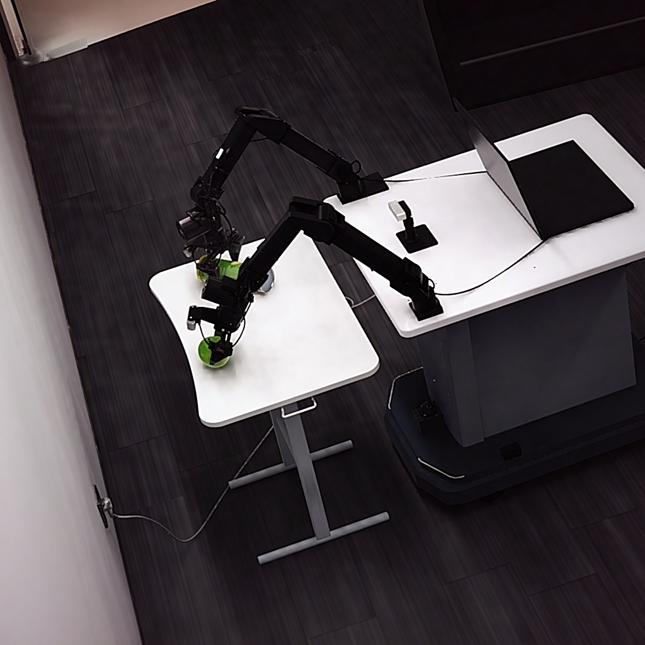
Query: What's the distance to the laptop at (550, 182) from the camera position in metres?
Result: 4.33 m
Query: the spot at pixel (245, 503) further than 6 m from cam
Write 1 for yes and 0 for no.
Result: 0
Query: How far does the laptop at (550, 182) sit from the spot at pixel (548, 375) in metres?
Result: 0.53 m
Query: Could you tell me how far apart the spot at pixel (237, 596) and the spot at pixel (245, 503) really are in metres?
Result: 0.36 m
